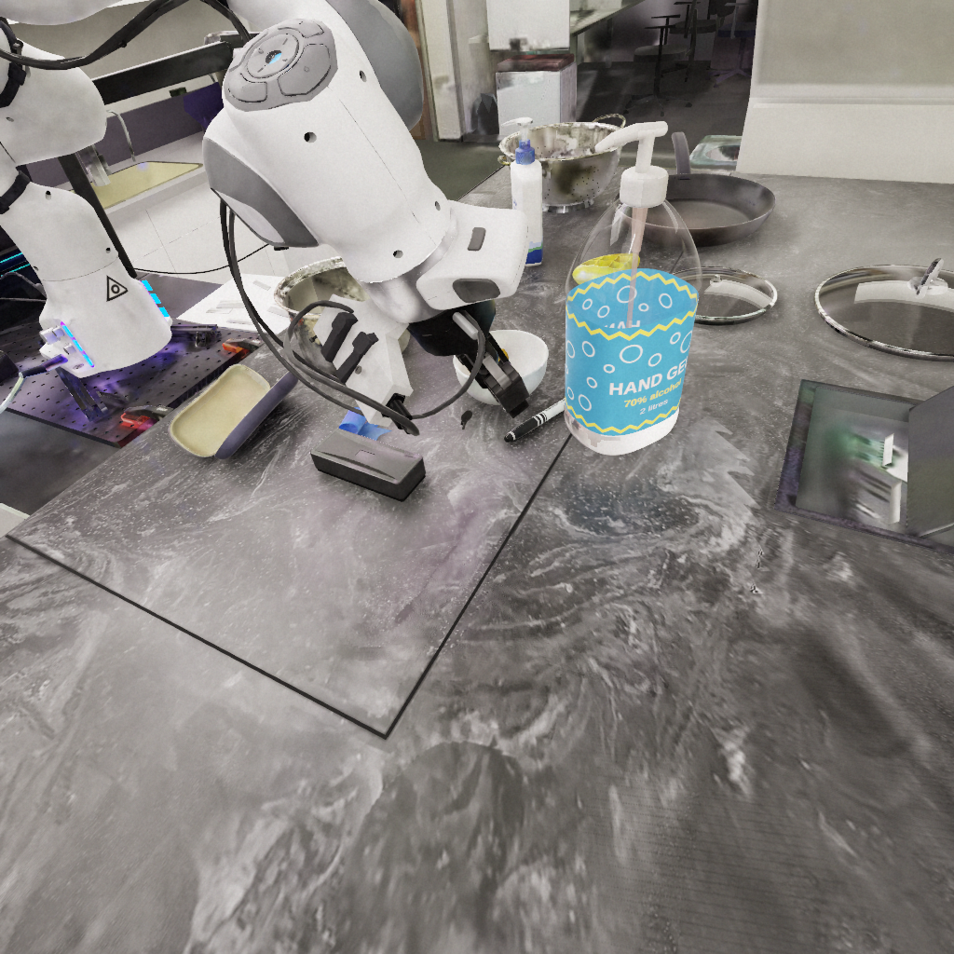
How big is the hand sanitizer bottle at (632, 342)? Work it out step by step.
Physical size ≈ 23.8 cm
Edges: (632, 452), (634, 206)
Size in the image = √((634 - 632)² + (452 - 206)²) = 246 px
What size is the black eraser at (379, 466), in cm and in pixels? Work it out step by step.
Physical size ≈ 12.7 cm
Edges: (317, 443), (421, 482)
Size in the image = √((421 - 317)² + (482 - 443)²) = 111 px
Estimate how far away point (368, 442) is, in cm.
63.7
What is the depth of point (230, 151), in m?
0.377
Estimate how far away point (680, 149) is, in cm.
115.3
